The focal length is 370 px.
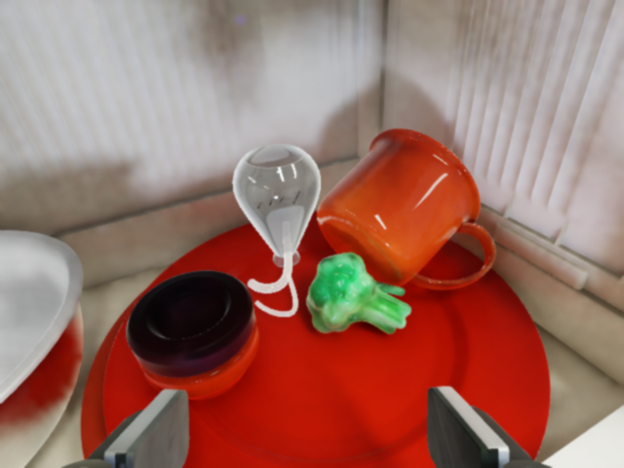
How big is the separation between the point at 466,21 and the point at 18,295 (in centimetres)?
34.4

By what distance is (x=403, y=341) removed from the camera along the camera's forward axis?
23.3 centimetres

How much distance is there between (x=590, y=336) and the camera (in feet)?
0.702

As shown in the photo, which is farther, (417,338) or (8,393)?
(417,338)

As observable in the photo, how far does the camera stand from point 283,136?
1.041ft

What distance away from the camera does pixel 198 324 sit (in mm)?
199

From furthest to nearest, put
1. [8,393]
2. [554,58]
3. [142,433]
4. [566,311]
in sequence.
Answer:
[566,311] > [554,58] > [8,393] > [142,433]

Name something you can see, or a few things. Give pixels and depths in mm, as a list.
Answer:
- dark round lid (201, 322): 200 mm
- red mug (396, 224): 212 mm
- small red pot (204, 384): 186 mm
- clear teardrop-shaped container (264, 182): 240 mm
- toy broccoli (341, 298): 211 mm

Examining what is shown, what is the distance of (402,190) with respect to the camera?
21.8 cm

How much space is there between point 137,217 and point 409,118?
233 mm

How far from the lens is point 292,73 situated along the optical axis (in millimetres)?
295

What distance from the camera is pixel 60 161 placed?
0.833 feet

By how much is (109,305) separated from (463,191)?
0.265 m

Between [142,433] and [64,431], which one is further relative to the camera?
[64,431]

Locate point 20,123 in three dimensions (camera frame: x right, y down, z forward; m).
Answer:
(-0.182, -0.069, 0.235)

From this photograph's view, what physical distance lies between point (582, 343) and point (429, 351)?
0.289 feet

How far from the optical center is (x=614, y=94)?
176 mm

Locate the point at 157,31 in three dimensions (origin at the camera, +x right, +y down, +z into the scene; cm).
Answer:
(-10.1, -13.2, 24.3)
